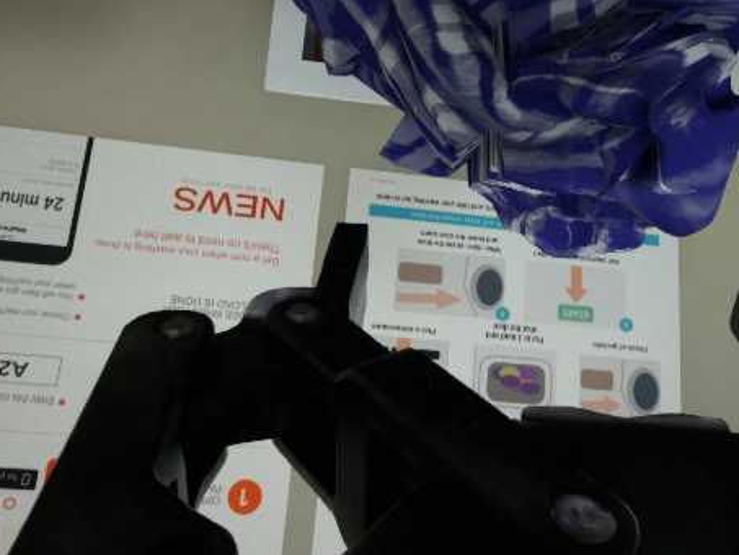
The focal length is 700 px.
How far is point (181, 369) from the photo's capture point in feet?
0.328

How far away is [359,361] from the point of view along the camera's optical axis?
0.333 feet

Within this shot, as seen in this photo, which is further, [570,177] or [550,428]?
[570,177]

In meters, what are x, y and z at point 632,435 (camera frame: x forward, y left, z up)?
(0.093, -0.036, -0.022)

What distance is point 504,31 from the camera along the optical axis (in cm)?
29.0

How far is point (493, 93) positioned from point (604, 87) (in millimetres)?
47

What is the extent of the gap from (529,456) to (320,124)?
77.5 cm

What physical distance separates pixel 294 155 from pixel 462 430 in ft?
2.471

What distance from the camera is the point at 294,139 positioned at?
32.19 inches

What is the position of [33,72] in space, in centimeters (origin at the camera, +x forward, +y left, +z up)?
(81.2, 37.1, 22.7)

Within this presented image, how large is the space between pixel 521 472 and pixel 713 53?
252mm

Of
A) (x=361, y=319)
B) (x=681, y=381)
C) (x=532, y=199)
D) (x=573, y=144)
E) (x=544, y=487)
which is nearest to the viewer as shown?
(x=544, y=487)

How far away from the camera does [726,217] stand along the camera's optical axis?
0.838 metres

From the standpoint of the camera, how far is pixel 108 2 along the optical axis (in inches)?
33.04

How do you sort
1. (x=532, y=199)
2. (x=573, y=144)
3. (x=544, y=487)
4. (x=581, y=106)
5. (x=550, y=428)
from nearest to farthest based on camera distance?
(x=544, y=487) → (x=550, y=428) → (x=581, y=106) → (x=573, y=144) → (x=532, y=199)

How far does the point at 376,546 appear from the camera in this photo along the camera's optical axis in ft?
0.253

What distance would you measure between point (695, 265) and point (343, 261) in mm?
793

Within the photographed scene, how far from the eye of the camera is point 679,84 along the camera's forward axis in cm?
26.2

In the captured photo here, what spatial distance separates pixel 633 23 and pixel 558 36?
30mm

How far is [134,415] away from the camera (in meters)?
0.091

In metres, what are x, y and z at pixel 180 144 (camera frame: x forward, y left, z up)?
(0.806, 0.210, 0.149)

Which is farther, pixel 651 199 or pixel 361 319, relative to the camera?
pixel 651 199

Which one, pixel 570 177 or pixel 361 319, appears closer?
pixel 361 319
